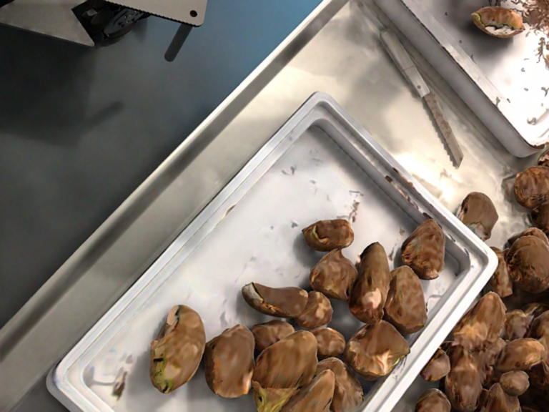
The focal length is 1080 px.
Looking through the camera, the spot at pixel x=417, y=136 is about 1.33 meters away.
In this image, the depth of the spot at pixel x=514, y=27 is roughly 1.37 meters.
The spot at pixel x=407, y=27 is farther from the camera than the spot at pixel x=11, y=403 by 0.25 meters.
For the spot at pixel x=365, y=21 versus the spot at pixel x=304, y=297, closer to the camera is the spot at pixel x=304, y=297.
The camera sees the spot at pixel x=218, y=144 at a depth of 1.24 meters.
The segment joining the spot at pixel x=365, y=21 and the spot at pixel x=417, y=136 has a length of 0.16 meters.
